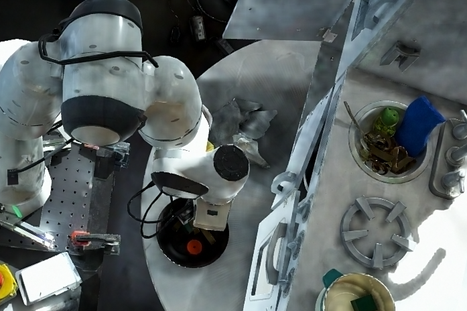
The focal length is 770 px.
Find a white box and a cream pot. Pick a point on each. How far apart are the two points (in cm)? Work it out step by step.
White box: pixel (31, 277), depth ≈ 166.2 cm
Cream pot: pixel (330, 302), depth ≈ 135.0 cm
Offset across the image ≈ 56.7 cm
Depth offset = 166.2 - 135.0 = 31.2 cm
Straight-line distance = √(offset across the image² + depth offset²) = √(56.7² + 31.2²) = 64.7 cm
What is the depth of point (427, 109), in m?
1.434
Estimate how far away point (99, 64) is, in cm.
104.6
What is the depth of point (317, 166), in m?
1.494
